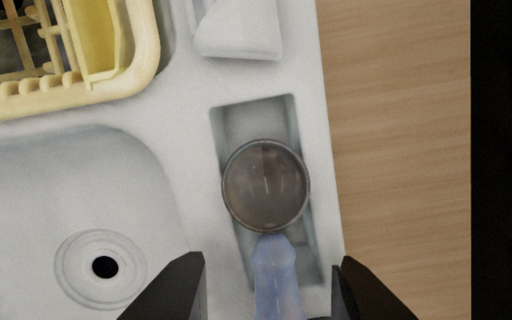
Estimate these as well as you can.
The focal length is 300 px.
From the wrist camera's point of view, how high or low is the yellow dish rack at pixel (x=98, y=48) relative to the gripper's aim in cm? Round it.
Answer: 8 centimeters up
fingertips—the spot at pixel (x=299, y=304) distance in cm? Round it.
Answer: around 3 centimeters
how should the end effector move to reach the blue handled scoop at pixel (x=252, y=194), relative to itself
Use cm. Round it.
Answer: 1 centimeter to the left, 2 centimeters up and 5 centimeters forward
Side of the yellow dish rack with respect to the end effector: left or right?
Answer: left
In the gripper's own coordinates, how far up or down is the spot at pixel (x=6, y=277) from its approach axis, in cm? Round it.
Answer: 6 centimeters down
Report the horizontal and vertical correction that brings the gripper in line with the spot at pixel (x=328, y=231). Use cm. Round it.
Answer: 3 centimeters to the right and 0 centimeters up
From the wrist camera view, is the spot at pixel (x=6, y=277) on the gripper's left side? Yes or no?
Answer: yes
